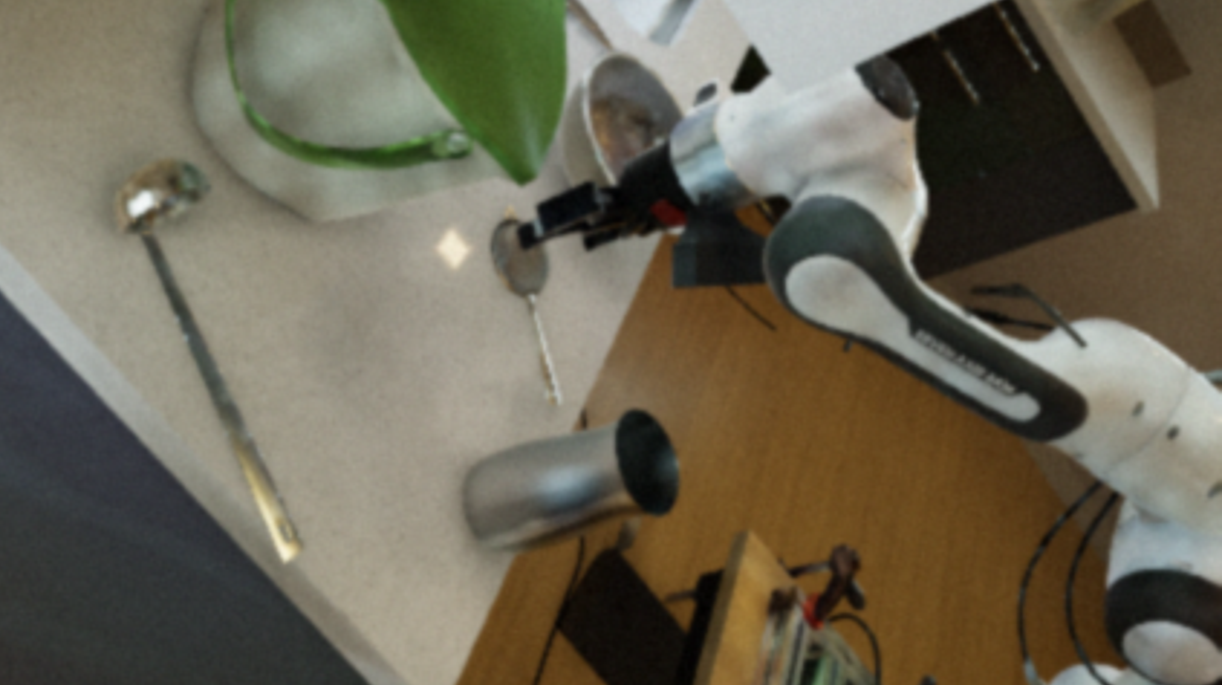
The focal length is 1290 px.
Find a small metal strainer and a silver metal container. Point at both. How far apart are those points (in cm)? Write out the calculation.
Small metal strainer: pixel (512, 258), depth ≈ 116.7 cm
Silver metal container: pixel (593, 495), depth ≈ 95.4 cm
Difference across the image ≈ 17.6 cm
Depth difference = 116.7 − 95.4 = 21.3 cm
Total distance = √(difference across the image² + depth difference²) = √(17.6² + 21.3²) = 27.6 cm
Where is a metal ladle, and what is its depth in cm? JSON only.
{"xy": [143, 200], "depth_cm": 84.4}
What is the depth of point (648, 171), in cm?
106.7
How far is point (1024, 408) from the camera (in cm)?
93.7
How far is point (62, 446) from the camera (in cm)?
96.0
